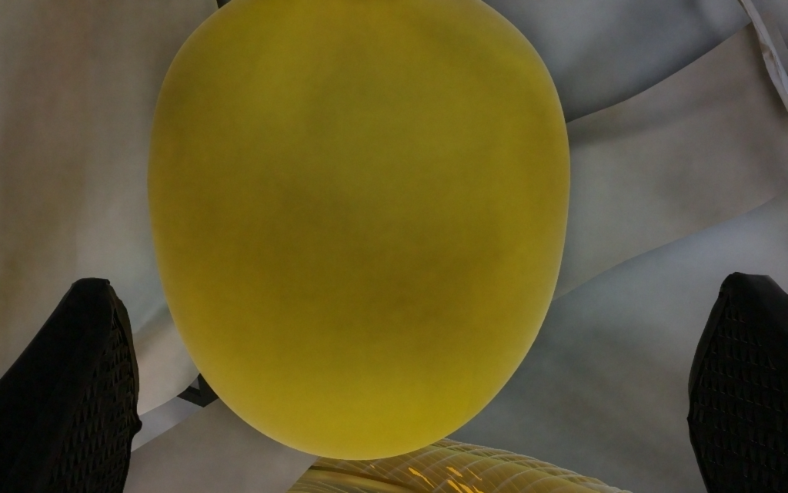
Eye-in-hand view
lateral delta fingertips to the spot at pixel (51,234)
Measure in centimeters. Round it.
My estimate is 5 centimeters to the left.
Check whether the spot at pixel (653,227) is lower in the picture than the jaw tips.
No.
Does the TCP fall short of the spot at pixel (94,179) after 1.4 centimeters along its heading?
yes
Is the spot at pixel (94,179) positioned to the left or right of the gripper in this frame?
The answer is left.
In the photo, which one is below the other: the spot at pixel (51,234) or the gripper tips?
In the photo, the gripper tips are below the spot at pixel (51,234).
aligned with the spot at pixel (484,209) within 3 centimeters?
yes
